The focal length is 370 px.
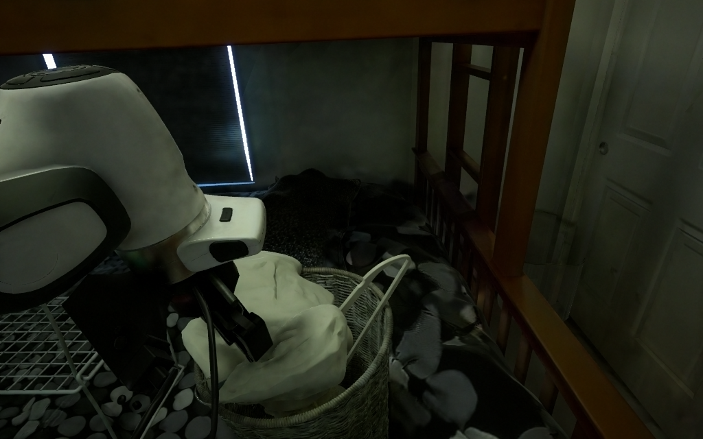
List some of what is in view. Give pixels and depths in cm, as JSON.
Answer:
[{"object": "white hanger", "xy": [359, 289], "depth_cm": 46.0}, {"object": "white wire shelf rack", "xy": [93, 403], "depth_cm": 61.5}]

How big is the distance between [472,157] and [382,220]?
30.15 inches

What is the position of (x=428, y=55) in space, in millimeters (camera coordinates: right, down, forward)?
(316, -670, 1527)

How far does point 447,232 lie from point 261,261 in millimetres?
909

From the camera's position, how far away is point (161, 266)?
0.314 meters

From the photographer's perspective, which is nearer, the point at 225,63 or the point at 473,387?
the point at 473,387

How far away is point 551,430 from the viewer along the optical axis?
0.616 metres

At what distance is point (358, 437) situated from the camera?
1.620 ft

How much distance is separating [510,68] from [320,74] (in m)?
0.931

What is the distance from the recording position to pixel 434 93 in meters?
1.716

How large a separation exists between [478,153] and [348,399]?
165.4 centimetres

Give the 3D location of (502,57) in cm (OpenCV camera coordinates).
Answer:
(37.7, -40.4, 93.0)

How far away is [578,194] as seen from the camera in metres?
1.802

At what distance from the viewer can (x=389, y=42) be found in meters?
1.610

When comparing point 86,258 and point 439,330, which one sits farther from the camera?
point 439,330

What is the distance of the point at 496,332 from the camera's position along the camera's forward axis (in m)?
1.933

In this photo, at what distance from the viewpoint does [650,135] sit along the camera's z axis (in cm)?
139.1

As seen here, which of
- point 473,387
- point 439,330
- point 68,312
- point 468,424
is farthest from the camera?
point 439,330
